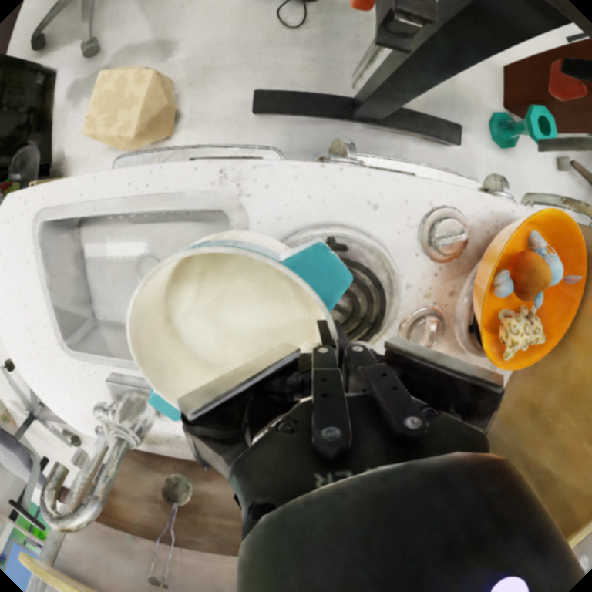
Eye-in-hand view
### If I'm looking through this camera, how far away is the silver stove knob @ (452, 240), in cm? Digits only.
20.3

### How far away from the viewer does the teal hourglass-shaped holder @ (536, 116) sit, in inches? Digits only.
17.6

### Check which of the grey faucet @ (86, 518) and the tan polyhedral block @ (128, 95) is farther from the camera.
tan polyhedral block

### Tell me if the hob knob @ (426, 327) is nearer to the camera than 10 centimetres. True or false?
False.

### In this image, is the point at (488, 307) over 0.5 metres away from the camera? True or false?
False.

